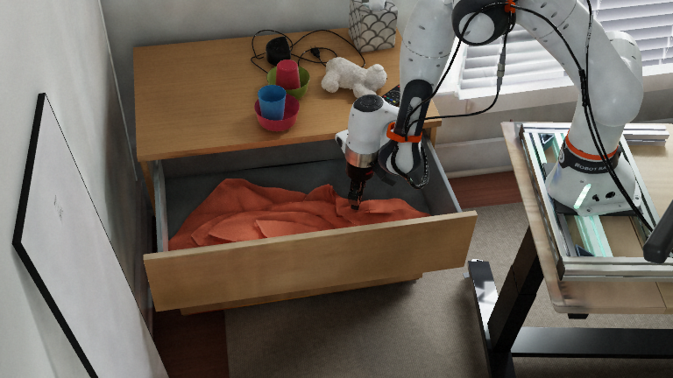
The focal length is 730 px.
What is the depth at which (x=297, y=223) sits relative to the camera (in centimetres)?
194.2

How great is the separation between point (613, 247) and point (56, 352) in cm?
121.9

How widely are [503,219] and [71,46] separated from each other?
1.70 metres

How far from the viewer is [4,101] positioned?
40.64 inches

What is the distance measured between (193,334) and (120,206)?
502 millimetres

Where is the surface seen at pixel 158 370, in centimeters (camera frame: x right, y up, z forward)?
(-43.4, -44.3, 177.8)

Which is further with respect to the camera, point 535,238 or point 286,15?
point 286,15

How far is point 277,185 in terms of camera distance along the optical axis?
6.875 ft

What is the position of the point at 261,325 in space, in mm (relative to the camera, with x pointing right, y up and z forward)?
(-242, -440, 2359)

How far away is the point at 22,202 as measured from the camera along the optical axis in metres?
1.05

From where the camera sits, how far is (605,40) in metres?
1.45

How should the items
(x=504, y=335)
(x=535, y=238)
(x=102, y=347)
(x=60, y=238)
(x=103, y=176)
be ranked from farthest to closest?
(x=504, y=335) → (x=103, y=176) → (x=535, y=238) → (x=102, y=347) → (x=60, y=238)

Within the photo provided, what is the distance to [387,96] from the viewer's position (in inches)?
78.06

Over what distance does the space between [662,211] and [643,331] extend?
0.66 m

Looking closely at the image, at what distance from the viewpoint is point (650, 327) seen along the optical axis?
238.7 centimetres

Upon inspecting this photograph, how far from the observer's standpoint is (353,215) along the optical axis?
1.97 m

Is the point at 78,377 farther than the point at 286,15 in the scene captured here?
No
